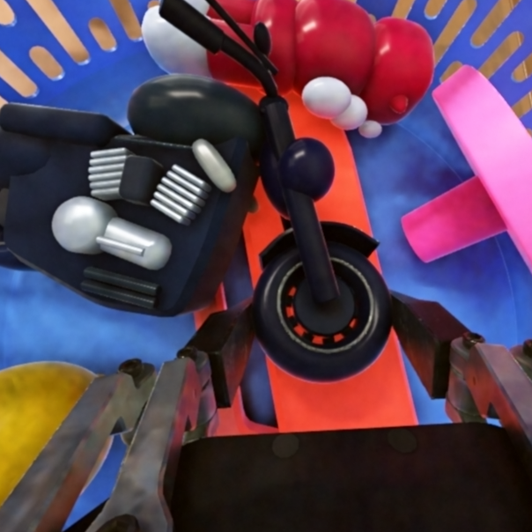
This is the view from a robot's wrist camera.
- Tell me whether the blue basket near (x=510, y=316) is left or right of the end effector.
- right
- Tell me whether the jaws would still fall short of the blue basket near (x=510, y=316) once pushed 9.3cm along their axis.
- no
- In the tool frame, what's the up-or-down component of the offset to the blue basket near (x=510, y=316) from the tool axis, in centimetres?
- down by 3.5cm
